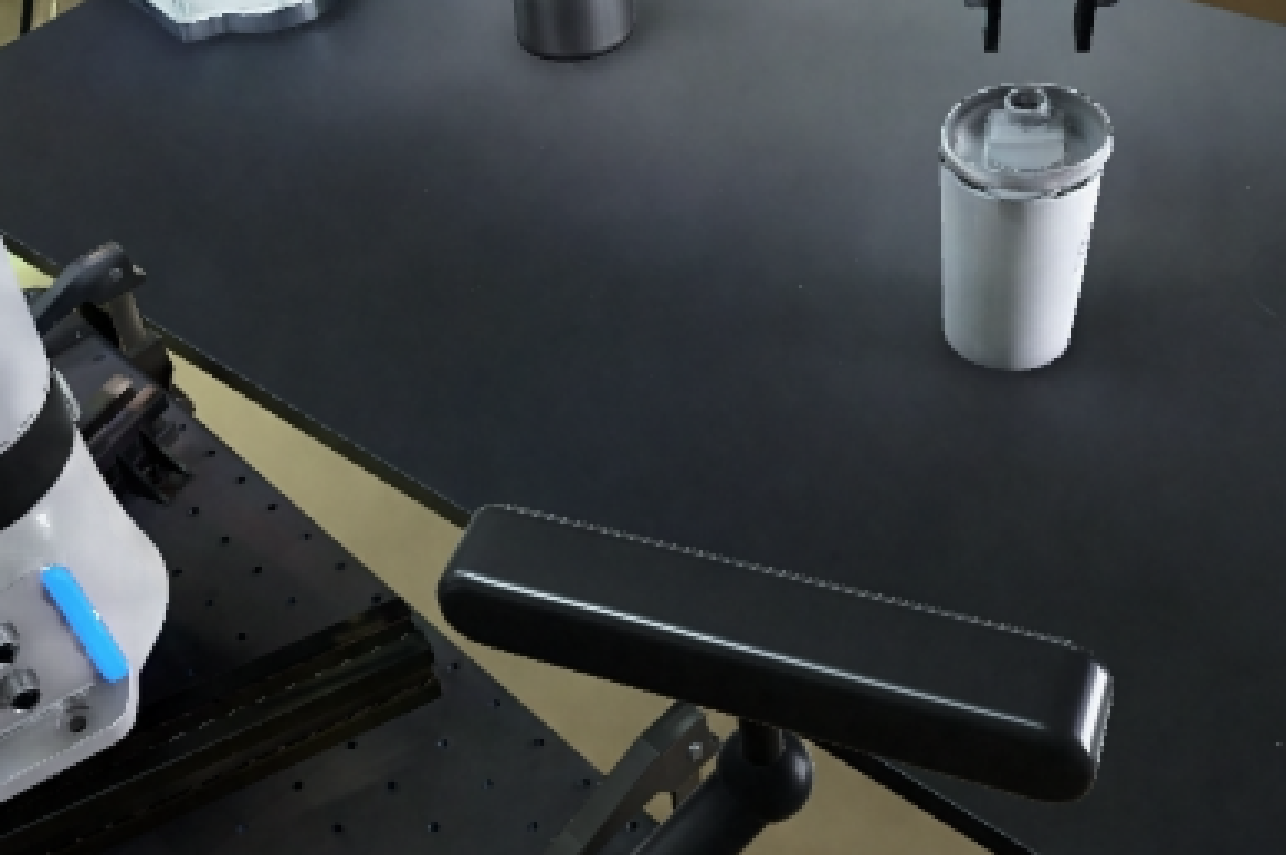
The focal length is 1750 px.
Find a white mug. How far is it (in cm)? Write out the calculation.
Pixel: (1002, 263)
Edge pixels: (941, 261), (1083, 270)
Apparent span = √((1083 - 941)² + (270 - 261)²) = 142 px
Real span ≈ 7.5 cm
Depth = focal length · real span / apparent span = 1750 · 7.5 / 142 = 92.4 cm
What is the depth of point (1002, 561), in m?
0.888
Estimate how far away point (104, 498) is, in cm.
77.4
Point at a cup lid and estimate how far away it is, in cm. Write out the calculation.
Pixel: (1049, 150)
Edge pixels: (942, 142), (1109, 142)
Apparent span = 1109 - 942 = 167 px
Real span ≈ 8.6 cm
Depth = focal length · real span / apparent span = 1750 · 8.6 / 167 = 90.1 cm
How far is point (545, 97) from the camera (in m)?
1.290
